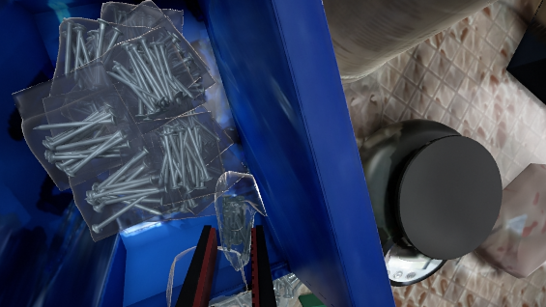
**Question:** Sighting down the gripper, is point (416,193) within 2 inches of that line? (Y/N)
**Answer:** N.

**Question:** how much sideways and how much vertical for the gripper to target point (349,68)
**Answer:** Right by 3.9 inches, then up by 4.0 inches.

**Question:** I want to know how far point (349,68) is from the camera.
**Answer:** About 6.3 inches.

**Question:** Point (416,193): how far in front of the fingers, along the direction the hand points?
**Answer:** About 1.8 inches.

